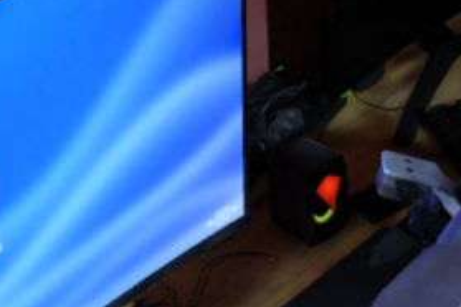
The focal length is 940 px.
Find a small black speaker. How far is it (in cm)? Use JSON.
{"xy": [298, 198], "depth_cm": 106.8}
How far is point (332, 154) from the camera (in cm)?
106.6
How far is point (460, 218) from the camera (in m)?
0.59
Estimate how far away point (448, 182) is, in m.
0.84
